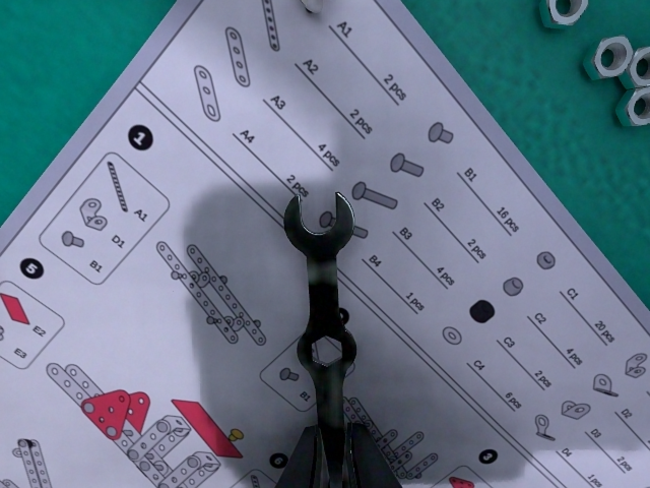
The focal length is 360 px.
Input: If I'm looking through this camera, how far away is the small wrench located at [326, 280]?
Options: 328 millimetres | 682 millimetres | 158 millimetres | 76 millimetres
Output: 76 millimetres
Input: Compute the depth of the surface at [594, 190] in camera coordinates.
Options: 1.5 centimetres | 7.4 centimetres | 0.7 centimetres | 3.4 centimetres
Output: 7.4 centimetres
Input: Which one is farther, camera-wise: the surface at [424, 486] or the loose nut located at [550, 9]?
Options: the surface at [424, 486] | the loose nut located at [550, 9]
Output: the surface at [424, 486]
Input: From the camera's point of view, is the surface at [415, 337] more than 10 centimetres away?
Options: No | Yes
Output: No
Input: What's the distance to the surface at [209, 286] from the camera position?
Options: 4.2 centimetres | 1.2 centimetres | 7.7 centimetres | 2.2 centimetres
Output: 7.7 centimetres
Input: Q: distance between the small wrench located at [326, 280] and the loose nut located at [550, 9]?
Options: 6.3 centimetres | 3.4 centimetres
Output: 6.3 centimetres
